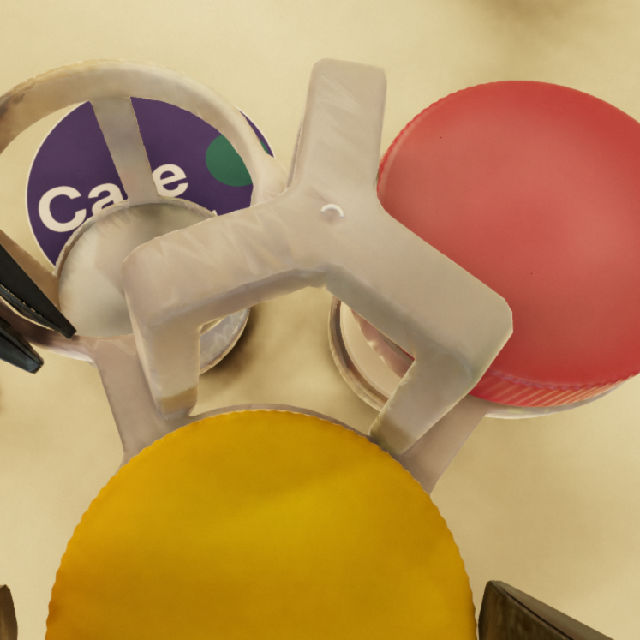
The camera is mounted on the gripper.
Which way, up or down in its own camera frame, should the end effector shift to point directly at the surface at (341, 169)?

For the fingers to point right at the surface at (341, 169), the wrist-cam view says move up.

Which way, up or down in its own camera frame, should the end effector shift to point directly at the surface at (327, 22)?

For the fingers to point right at the surface at (327, 22), the wrist-cam view says move up.

How much lateral travel brings the tool tip in line with the surface at (341, 169)?

The lateral shift required before the jaws line up with the surface at (341, 169) is 0.016 meters right.

What's the remaining forward stroke to the surface at (341, 169)?

The forward offset of the surface at (341, 169) from the gripper's fingertips along the gripper's pointing direction is 0.008 meters.

left/right distance from the fingertips to the surface at (327, 22)

The side-to-side move that centers the gripper on the surface at (327, 22) is 0.044 meters right.

Estimate how much forward motion is left before the fingertips draw level with the surface at (327, 22).

The fingertips would come level with the surface at (327, 22) after a forward move of 0.212 meters.

